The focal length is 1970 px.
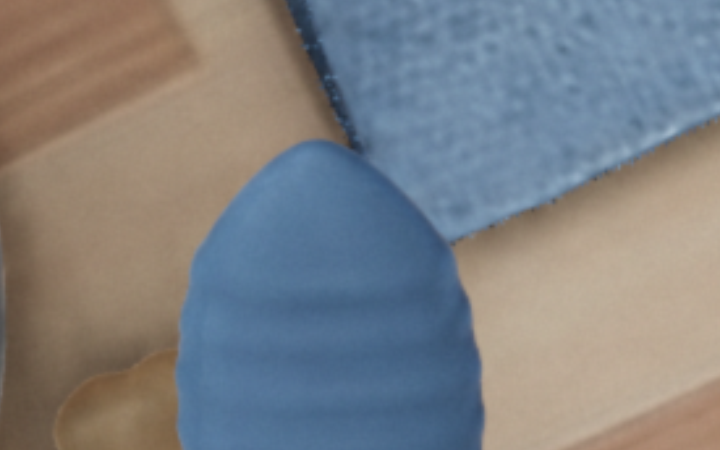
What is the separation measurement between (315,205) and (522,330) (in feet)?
0.341

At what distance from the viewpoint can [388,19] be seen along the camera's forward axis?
0.681 ft

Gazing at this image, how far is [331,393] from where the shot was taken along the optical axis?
137 millimetres

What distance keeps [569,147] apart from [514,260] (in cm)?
1.8

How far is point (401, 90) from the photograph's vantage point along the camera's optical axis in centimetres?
21.0

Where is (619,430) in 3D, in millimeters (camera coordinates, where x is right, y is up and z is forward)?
(31, -24, 231)

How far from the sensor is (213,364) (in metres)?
0.137

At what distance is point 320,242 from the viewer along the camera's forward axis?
0.128 meters

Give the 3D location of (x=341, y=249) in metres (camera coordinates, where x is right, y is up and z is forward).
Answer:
(-0.001, -0.002, 0.129)

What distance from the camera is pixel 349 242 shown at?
128 mm

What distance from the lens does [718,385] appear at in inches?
9.03

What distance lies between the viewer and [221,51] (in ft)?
0.714

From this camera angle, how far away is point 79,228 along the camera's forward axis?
22.4cm

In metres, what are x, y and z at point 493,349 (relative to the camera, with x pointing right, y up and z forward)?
(0.015, -0.014, 0.228)
